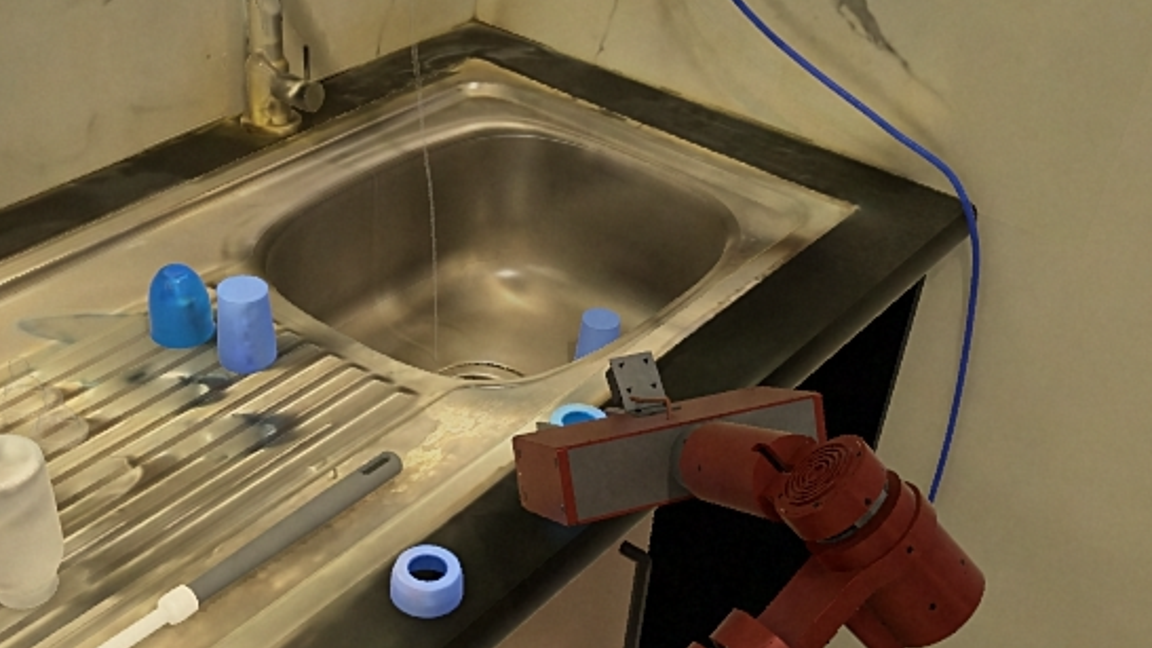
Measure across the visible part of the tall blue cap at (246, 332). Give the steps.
Real span ≈ 7.0 cm
Endpoints: (246, 276), (246, 373)
Span in the image = 373 - 276 = 97 px
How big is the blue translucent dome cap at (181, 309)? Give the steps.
Real span ≈ 6.2 cm
Endpoints: (181, 263), (181, 347)
Span in the image = 347 - 263 = 84 px
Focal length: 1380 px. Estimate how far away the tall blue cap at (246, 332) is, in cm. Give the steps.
Depth = focal length * real span / span in the image = 1380 * 7.0 / 97 = 99.6 cm
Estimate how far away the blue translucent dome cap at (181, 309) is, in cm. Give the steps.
Depth = focal length * real span / span in the image = 1380 * 6.2 / 84 = 101.9 cm
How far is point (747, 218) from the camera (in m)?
1.257
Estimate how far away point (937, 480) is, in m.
1.454
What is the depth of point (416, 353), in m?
1.346
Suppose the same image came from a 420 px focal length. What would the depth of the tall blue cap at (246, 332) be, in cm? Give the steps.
Depth = focal length * real span / span in the image = 420 * 7.0 / 97 = 30.3 cm
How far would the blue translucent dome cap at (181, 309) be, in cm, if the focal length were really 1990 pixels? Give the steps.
Depth = focal length * real span / span in the image = 1990 * 6.2 / 84 = 146.9 cm
